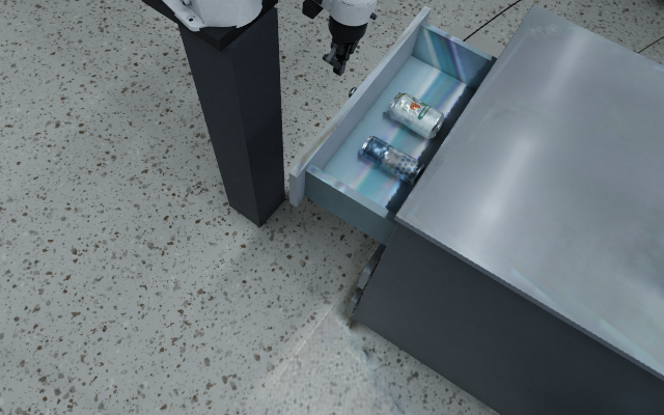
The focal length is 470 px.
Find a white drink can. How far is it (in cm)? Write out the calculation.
Pixel: (414, 112)
Opposite edges: (392, 101), (439, 128)
Size in the image = √((439 - 392)² + (128 - 101)²) = 54 px
True size ≈ 12.3 cm
Distance = focal length × true size / size in the image = 470 × 12.3 / 54 = 107.1 cm
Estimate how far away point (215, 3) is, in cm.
82.2
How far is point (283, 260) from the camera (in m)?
1.590
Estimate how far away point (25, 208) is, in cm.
160.6
